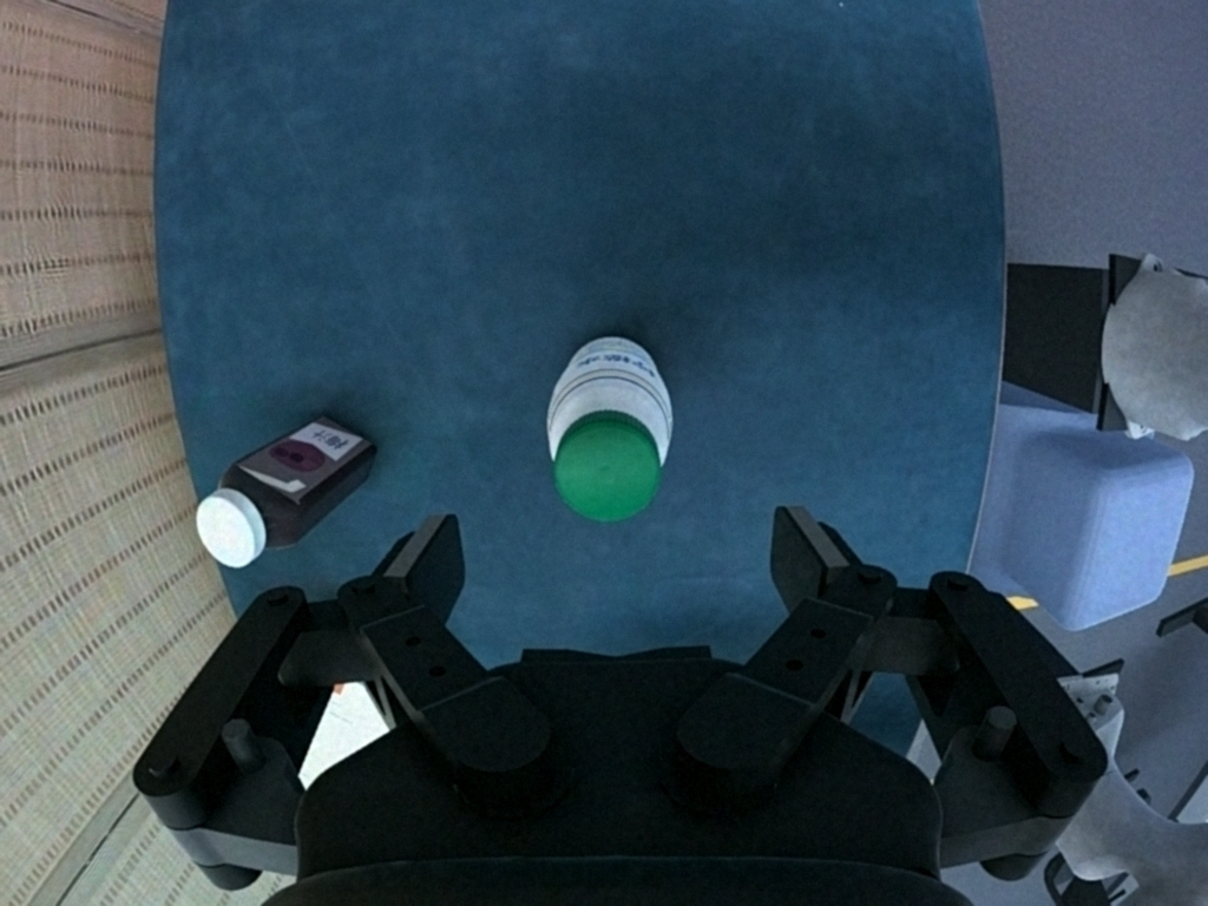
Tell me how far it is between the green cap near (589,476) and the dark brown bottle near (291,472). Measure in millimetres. Around 221 mm.
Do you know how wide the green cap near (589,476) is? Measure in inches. Just about 1.6 in.
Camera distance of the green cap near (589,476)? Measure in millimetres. The depth is 209 mm.
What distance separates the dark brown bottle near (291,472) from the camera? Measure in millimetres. 315 mm, roughly.
